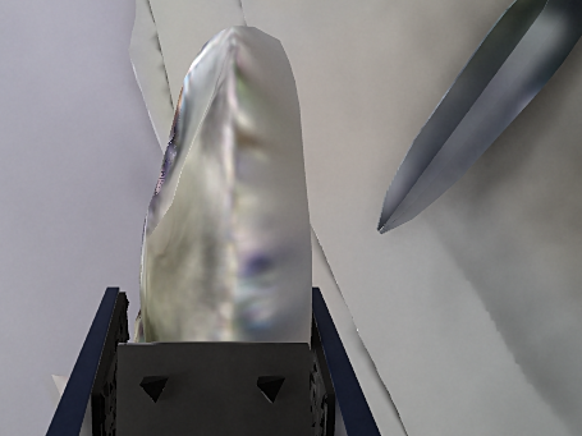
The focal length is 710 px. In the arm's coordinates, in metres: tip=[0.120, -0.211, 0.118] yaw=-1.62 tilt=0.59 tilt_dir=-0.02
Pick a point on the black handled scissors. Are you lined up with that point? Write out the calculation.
Black handled scissors: at (496, 93)
Where the gripper would land: (218, 352)
Error right in the picture ≈ 0.117 m
Error up in the picture ≈ 0.099 m
Picture right, in the arm's axes = (cos(yaw), sin(yaw)) = (cos(-1.62), sin(-1.62)) = (-0.049, -0.999)
Picture up, in the arm's axes = (-sin(yaw), cos(yaw)) = (0.999, -0.049)
Move = error right × picture right + error up × picture up = 0.117 × (-0.049, -0.999) + 0.099 × (0.999, -0.049) = (0.093, -0.122) m
New position = tip + move = (0.120, -0.211) + (0.093, -0.122) = (0.213, -0.333) m
Length of the move = √(0.093² + (-0.122)²) = 0.153 m
Lined up (within 0.02 m)? 0.153 ≥ 0.02, so no
